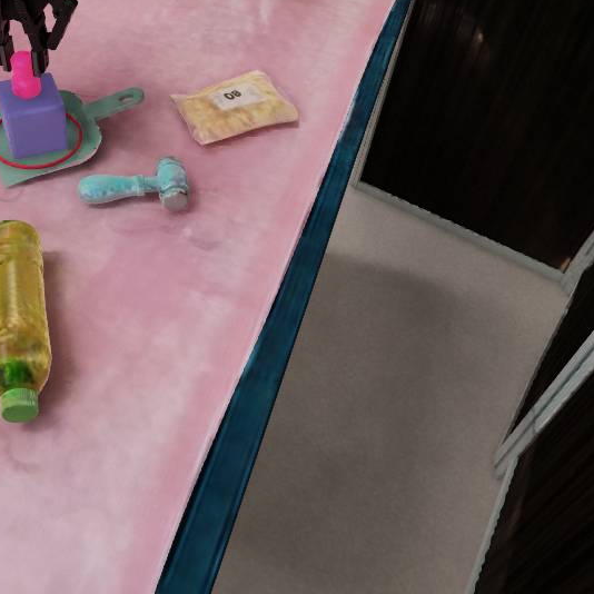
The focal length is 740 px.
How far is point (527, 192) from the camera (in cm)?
170.6
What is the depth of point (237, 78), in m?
1.034
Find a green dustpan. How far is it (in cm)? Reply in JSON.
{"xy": [91, 131], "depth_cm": 92.9}
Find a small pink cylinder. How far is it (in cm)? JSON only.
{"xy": [32, 87], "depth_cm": 86.1}
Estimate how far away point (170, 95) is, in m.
0.997
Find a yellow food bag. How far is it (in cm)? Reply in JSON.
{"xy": [209, 125], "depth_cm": 94.6}
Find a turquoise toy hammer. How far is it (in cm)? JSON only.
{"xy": [171, 178], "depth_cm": 84.6}
